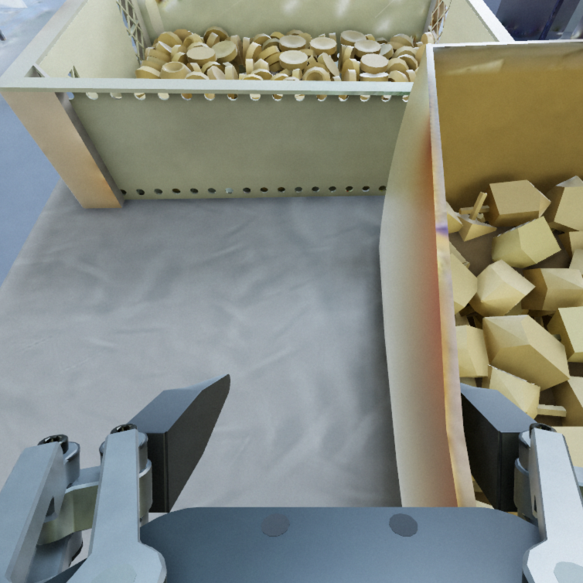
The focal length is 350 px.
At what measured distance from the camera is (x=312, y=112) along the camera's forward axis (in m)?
0.297

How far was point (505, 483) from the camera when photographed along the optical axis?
0.087m

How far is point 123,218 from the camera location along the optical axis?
0.380 metres

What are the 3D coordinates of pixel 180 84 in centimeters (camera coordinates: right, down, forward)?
(-8.7, -16.6, 27.2)

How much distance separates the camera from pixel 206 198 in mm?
390

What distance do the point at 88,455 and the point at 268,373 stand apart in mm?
134

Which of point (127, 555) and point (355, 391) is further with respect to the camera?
point (355, 391)

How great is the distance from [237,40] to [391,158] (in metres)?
0.313

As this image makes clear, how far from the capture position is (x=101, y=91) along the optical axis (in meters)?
0.272

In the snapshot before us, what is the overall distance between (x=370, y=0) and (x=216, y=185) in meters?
0.369

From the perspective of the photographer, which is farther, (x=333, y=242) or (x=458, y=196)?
(x=333, y=242)

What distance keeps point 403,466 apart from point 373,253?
0.219 m

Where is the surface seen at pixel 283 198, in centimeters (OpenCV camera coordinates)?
(-0.7, -10.7, 38.8)

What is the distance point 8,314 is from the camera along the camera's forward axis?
0.330m

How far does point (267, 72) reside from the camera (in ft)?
1.397

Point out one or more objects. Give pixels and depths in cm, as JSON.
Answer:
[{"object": "white plastic crate", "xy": [159, 131], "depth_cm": 31.7}]

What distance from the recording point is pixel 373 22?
0.479 meters

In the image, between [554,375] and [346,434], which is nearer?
[554,375]
